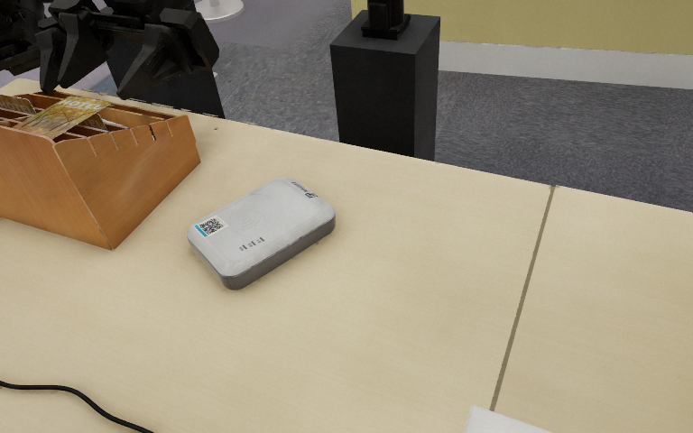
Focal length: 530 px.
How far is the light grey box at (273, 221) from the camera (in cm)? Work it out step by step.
Physical size ≈ 12.6 cm
Edges: (204, 263), (317, 195)
Size in pixels = √((317 − 204)² + (263 − 195)²) = 132 px
Depth = focal length × physical size ÷ size in pixels = 530 × 12.6 ÷ 132 = 50.6 cm
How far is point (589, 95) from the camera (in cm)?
201.4
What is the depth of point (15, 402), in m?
0.41
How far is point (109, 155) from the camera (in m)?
0.50
